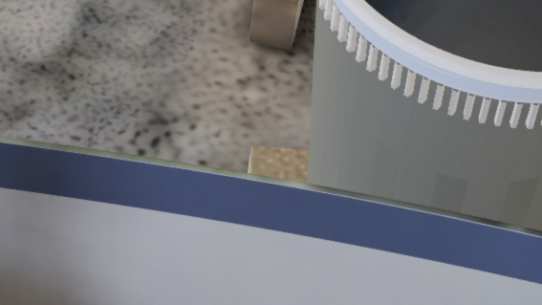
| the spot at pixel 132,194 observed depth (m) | 0.646 |
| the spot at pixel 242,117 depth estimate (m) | 0.807 |
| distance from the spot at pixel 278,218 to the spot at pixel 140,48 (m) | 0.189 |
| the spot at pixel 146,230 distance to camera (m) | 0.655 |
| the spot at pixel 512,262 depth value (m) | 0.643 |
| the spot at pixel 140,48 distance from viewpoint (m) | 0.822 |
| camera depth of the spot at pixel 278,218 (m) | 0.646 |
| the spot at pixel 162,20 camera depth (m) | 0.831 |
